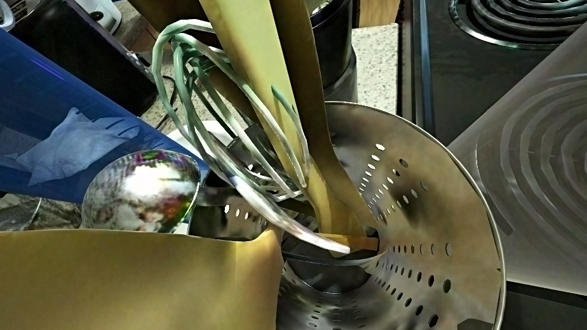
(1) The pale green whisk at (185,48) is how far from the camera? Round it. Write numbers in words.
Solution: six centimetres
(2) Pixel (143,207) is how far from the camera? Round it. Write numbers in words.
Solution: seven centimetres
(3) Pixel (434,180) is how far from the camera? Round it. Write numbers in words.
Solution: nine centimetres
